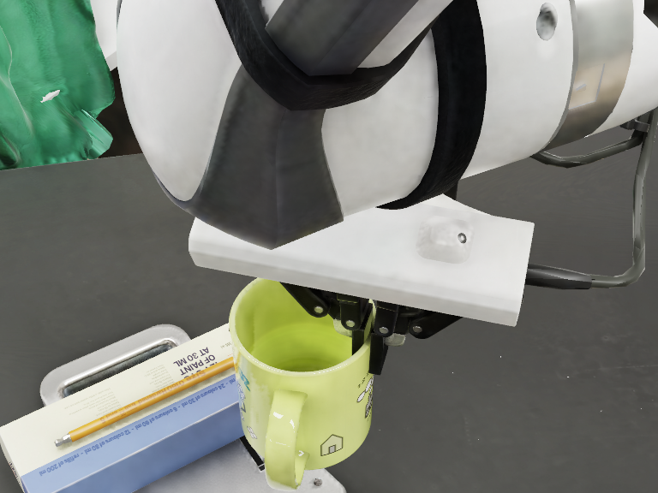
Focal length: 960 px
The distance from the camera to pixel <539, 29> is 0.256 metres.
Going straight from pixel <539, 29> to the orange rod at pixel <224, 365> covers 0.491 metres.
Relative to the camera, the orange rod at pixel <224, 365> sits at a depth of 0.706 metres.
The camera is separated from pixel <398, 222> by 0.373 metres.
